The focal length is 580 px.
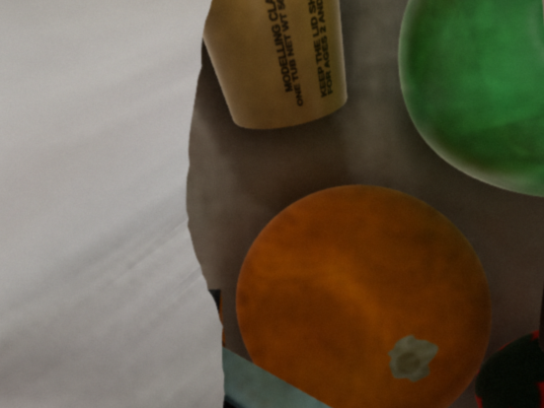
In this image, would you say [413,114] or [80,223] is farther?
[413,114]

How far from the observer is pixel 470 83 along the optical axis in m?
0.137

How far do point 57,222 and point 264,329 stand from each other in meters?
0.104

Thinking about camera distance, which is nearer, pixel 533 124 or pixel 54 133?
pixel 54 133

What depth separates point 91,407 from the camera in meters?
0.078

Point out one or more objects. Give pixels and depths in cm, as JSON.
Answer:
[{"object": "orange", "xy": [356, 273], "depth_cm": 14.5}]

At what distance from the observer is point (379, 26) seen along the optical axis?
0.639 feet

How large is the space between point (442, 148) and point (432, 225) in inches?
0.84

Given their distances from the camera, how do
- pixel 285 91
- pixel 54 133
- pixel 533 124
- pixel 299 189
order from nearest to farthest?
1. pixel 54 133
2. pixel 533 124
3. pixel 285 91
4. pixel 299 189

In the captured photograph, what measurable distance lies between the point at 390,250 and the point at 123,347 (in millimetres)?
84

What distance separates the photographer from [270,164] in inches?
7.99

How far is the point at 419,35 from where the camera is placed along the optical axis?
0.148 meters

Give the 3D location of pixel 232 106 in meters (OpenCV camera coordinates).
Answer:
(-0.012, -0.029, 0.174)

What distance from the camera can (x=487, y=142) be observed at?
143 millimetres

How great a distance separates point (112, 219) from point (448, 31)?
0.097 metres

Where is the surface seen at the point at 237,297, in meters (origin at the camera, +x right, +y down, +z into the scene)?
(-0.011, 0.028, 0.177)

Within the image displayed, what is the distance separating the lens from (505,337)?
225 millimetres

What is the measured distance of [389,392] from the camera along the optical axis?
0.148 metres
